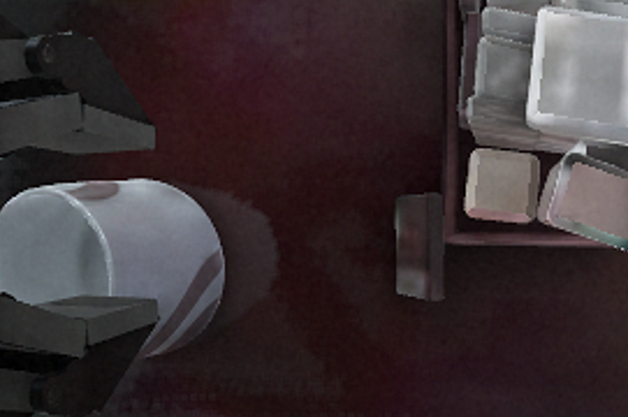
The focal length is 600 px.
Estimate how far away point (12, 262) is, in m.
0.267
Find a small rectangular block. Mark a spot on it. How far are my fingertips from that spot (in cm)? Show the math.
Where the fingertips would meet: pixel (115, 224), depth ≈ 16.1 cm
Small rectangular block: pixel (425, 260), depth ≈ 24.8 cm
Forward = object depth − fingertip depth = 24.8 − 16.1 = 8.7 cm
Right of the fingertips ≈ 9.8 cm
Down from the fingertips ≈ 1.9 cm
Straight-line distance = √(forward² + right² + down²) = √(8.7² + 9.8² + 1.9²) = 13.2 cm
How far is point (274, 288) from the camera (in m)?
0.305
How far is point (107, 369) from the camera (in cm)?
12.9
